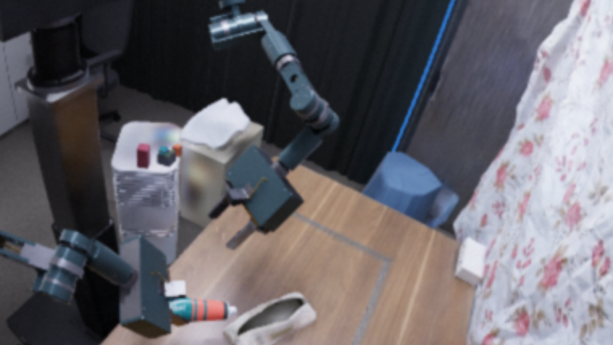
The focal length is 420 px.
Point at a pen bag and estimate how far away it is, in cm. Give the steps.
Position in the image: (270, 315)
Edges: (259, 306), (279, 339)
Size in pixels = √((279 - 259)² + (339 - 306)²) = 39 px
Real size ≈ 8.5 cm
Distance = focal length × real size / size in pixels = 420 × 8.5 / 39 = 91.5 cm
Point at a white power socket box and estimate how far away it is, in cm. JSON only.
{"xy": [471, 257], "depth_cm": 110.9}
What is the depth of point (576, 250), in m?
0.523
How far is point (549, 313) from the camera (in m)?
0.565
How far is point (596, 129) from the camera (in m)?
0.601
